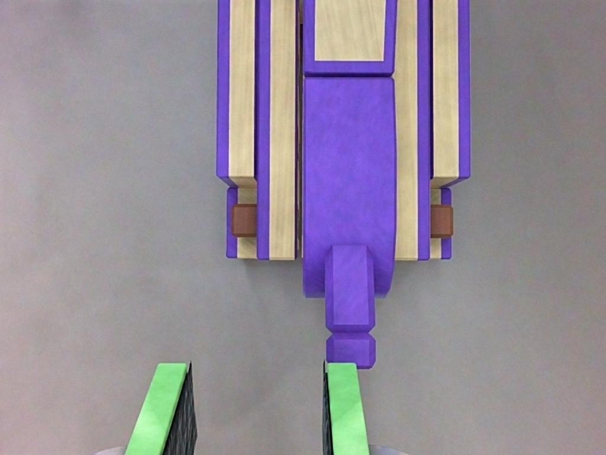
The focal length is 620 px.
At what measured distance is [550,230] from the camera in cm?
33.5

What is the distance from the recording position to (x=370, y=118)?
0.208 meters

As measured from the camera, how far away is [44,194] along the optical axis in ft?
1.107

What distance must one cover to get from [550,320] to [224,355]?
176 millimetres

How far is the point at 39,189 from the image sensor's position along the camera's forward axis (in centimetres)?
33.7

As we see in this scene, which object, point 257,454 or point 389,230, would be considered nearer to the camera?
point 389,230

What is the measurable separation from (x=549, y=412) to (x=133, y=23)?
309 mm

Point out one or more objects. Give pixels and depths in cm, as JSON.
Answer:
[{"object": "purple curved toy block", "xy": [341, 214], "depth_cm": 20.6}, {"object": "rectangular wooden toy block", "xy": [453, 145], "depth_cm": 24.1}]

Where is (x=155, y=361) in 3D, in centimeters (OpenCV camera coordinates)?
(-7.9, 7.2, 33.4)

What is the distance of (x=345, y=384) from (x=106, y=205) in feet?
0.771

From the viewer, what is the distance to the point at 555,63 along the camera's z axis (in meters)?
0.338

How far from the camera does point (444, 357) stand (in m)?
0.333

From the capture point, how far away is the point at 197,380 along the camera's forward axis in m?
0.333

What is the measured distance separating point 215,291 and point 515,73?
0.202 m

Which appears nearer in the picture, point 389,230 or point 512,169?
point 389,230

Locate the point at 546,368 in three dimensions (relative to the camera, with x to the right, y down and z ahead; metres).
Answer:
(0.131, 0.076, 0.332)

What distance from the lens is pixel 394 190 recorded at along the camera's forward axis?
0.675ft

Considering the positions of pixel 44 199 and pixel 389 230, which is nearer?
pixel 389 230
